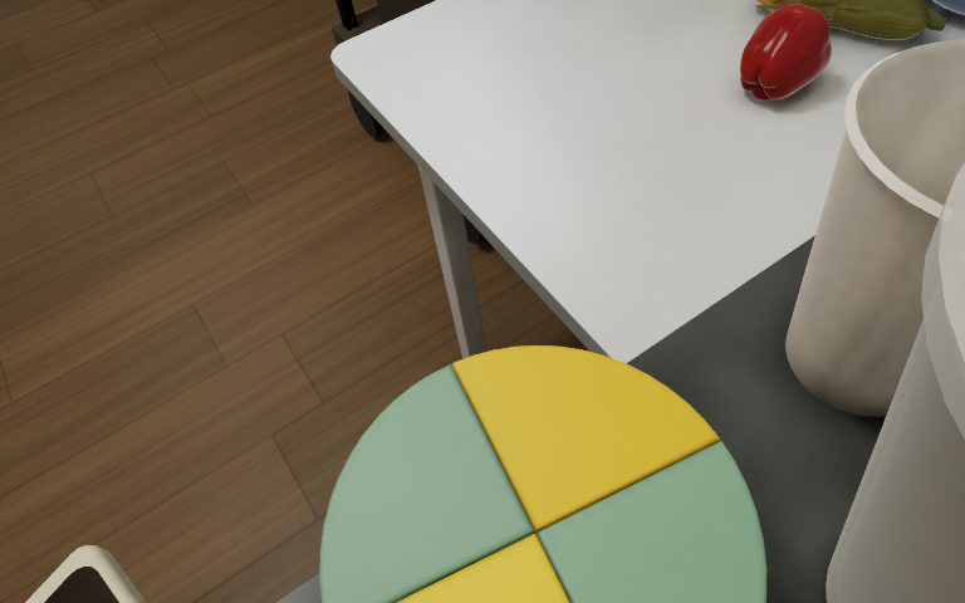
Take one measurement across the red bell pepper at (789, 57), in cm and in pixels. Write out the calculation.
Physical size ≈ 7.6 cm
Opposite edges: (757, 25), (812, 80)
Size in pixels = sqrt((812 - 757)^2 + (80 - 25)^2) = 78 px
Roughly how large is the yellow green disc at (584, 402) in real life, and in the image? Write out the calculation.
Physical size ≈ 3.7 cm
Opposite edges: (493, 448), (645, 373)
Size in pixels = sqrt((645 - 493)^2 + (448 - 373)^2) = 169 px
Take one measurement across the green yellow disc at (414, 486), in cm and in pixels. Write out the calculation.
Physical size ≈ 3.7 cm
Opposite edges: (322, 533), (492, 448)
Size in pixels = sqrt((492 - 322)^2 + (533 - 448)^2) = 190 px
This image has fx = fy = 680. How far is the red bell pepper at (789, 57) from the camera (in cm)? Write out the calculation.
Depth = focal length * physical size / size in pixels = 680 * 7.6 / 78 = 66.3 cm
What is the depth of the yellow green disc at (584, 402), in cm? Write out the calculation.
Depth = focal length * physical size / size in pixels = 680 * 3.7 / 169 = 14.9 cm
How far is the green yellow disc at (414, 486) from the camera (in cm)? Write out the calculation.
Depth = focal length * physical size / size in pixels = 680 * 3.7 / 190 = 13.2 cm
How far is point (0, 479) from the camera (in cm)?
136.6
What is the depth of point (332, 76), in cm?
205.3
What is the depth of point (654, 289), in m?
0.572
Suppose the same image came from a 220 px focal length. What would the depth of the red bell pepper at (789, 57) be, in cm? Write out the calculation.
Depth = focal length * physical size / size in pixels = 220 * 7.6 / 78 = 21.4 cm
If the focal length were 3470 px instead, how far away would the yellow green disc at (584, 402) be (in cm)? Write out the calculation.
Depth = focal length * physical size / size in pixels = 3470 * 3.7 / 169 = 76.0 cm
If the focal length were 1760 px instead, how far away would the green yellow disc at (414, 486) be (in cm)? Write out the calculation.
Depth = focal length * physical size / size in pixels = 1760 * 3.7 / 190 = 34.3 cm
